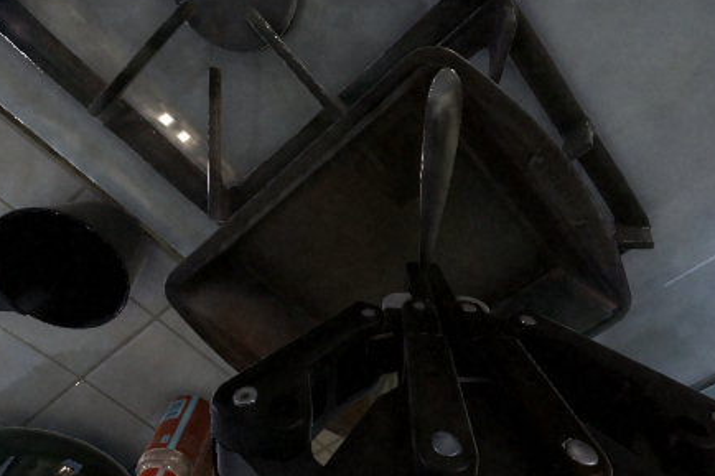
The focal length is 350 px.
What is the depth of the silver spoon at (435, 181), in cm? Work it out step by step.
Real span ~ 8.7 cm
Opposite edges: (427, 268), (447, 67)
Span in the image = sqrt((447 - 427)**2 + (268 - 67)**2) = 202 px
Distance = focal length * real span / span in the image = 350 * 8.7 / 202 = 15.1 cm
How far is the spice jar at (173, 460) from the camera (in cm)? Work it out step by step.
Real span ~ 4.2 cm
Opposite edges: (146, 449), (194, 469)
Span in the image = sqrt((194 - 146)**2 + (469 - 449)**2) = 52 px
Distance = focal length * real span / span in the image = 350 * 4.2 / 52 = 28.3 cm
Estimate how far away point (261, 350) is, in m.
0.23
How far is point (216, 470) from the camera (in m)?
0.08
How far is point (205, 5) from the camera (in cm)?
23.0
